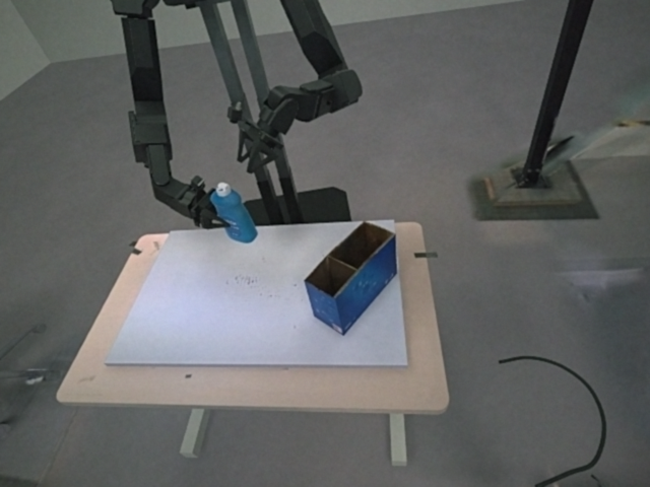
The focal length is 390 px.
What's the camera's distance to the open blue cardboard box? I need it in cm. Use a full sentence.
The open blue cardboard box has a depth from the camera of 92.6 cm.
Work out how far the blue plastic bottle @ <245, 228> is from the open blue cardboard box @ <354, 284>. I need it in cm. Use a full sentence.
In the real scene, the blue plastic bottle @ <245, 228> and the open blue cardboard box @ <354, 284> are separated by 33.0 cm, point to point.
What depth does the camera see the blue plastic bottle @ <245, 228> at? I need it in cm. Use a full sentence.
The z-distance from the camera to the blue plastic bottle @ <245, 228> is 102.4 cm.
